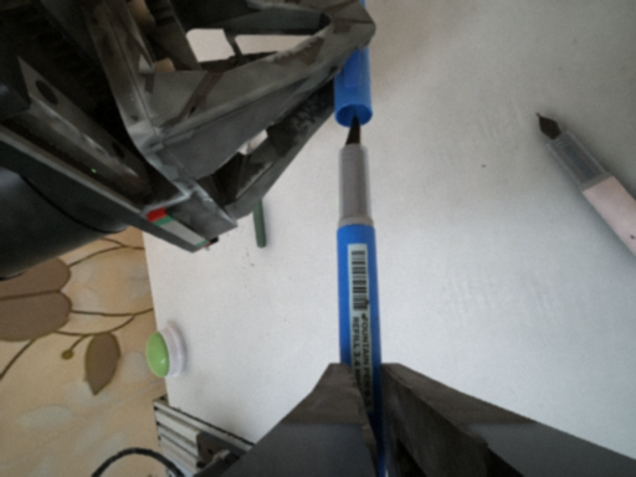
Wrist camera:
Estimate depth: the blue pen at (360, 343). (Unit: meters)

0.076

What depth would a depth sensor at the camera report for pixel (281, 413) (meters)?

0.314

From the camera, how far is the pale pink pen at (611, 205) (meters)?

0.127

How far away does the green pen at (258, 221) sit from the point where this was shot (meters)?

0.303

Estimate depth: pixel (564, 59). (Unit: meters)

0.143

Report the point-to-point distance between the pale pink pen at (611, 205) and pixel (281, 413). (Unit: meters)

0.328

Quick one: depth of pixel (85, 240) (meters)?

0.092

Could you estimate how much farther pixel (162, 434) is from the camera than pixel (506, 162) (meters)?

0.405

